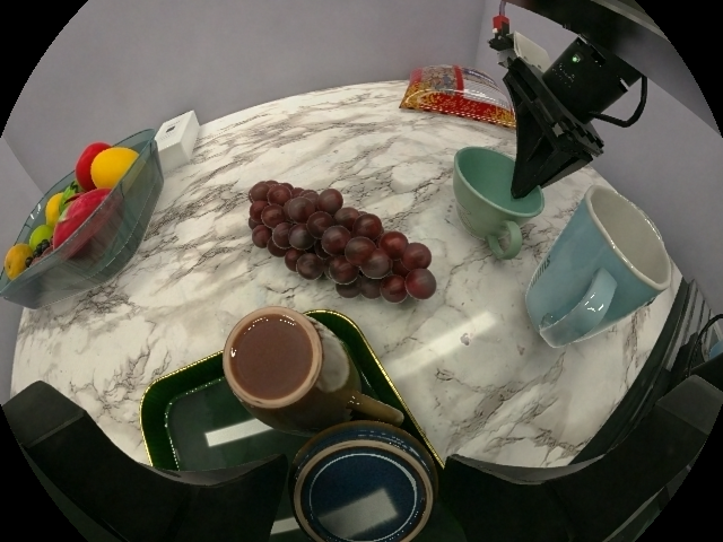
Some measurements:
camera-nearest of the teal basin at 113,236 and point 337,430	point 337,430
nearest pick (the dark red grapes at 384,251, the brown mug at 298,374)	the brown mug
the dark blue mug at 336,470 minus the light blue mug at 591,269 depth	-1.3 in
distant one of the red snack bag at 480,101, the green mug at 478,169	the red snack bag
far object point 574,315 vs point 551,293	point 551,293
